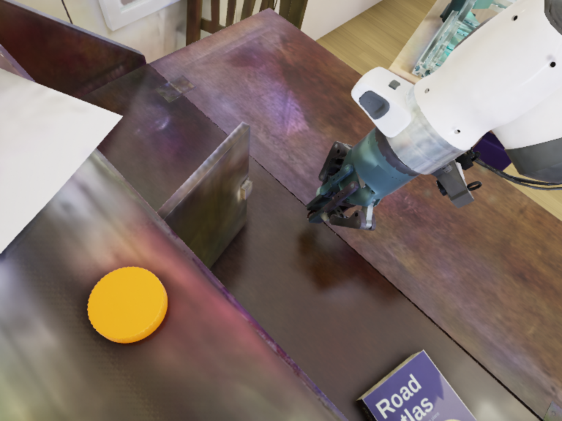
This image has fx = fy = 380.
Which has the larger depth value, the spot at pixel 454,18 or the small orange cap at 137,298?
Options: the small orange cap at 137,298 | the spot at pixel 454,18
the spot at pixel 454,18
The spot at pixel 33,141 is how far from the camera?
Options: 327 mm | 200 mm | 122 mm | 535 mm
327 mm
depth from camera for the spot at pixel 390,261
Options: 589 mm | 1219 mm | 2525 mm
589 mm
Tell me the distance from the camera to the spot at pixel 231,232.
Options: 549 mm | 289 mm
549 mm
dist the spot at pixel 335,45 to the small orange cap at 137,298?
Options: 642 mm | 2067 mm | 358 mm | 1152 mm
2067 mm
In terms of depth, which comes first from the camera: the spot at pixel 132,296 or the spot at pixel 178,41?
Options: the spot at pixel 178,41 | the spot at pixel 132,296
the spot at pixel 132,296
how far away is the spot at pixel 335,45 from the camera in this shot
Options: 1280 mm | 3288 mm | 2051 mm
2051 mm
